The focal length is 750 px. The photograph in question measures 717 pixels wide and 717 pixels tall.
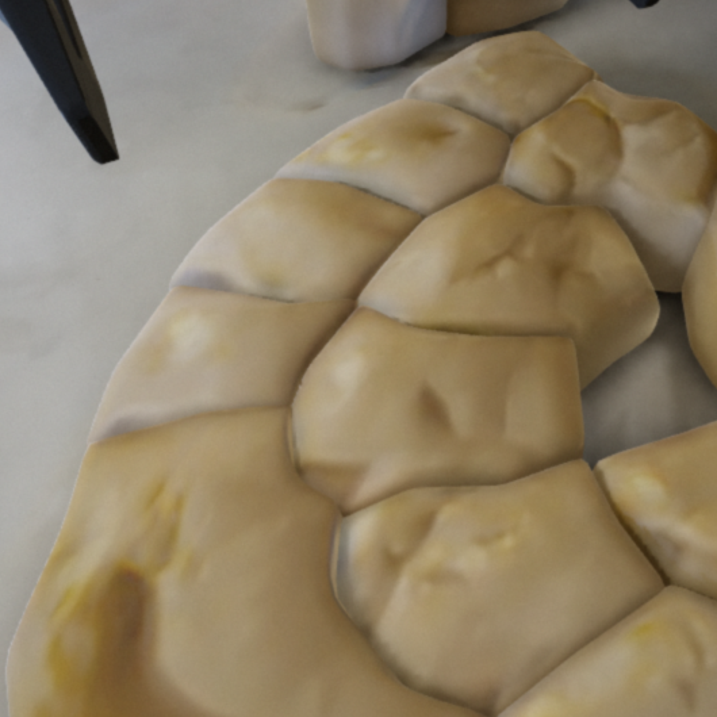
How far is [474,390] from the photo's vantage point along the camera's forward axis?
144mm

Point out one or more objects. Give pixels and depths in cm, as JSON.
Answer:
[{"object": "dough portion", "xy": [499, 286], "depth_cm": 15.7}]

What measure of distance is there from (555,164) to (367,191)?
0.045 meters

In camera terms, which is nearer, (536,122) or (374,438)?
(374,438)

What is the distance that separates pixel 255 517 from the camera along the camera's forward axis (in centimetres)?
13.2

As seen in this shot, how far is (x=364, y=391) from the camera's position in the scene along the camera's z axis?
0.475 feet

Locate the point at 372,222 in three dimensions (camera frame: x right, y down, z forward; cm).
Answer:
(0.3, -3.1, 17.3)

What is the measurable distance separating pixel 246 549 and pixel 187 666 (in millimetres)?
20

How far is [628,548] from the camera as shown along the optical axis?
0.127 m

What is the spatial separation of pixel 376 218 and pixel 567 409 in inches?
2.44

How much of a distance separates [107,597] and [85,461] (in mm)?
33

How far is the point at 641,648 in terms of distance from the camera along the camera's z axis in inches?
4.55

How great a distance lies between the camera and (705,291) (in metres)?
0.169

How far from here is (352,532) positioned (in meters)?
0.134

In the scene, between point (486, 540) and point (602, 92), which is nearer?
point (486, 540)

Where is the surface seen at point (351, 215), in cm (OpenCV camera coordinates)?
(-0.2, -3.3, 17.4)

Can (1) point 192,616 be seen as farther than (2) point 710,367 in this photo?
No

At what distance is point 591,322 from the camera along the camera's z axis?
16.1 cm
